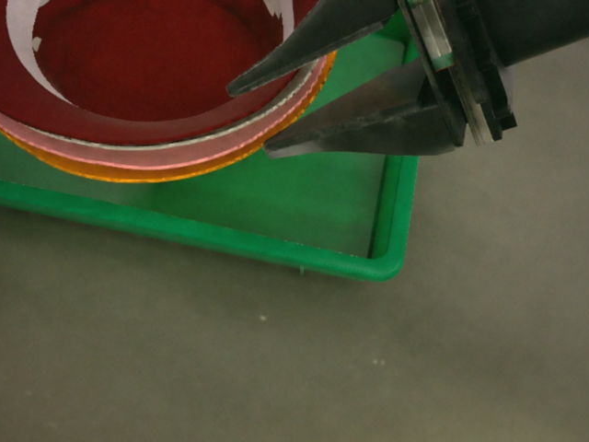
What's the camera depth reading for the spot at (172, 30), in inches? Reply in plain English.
Looks like 18.4 in.
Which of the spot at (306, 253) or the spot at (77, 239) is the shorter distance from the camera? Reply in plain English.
It's the spot at (306, 253).
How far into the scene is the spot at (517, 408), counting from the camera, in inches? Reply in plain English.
I'd say 16.3 in.
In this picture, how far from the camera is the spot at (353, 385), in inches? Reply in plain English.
Maybe 16.4 in.
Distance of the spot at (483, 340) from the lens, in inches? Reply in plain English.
16.9 in from the camera.
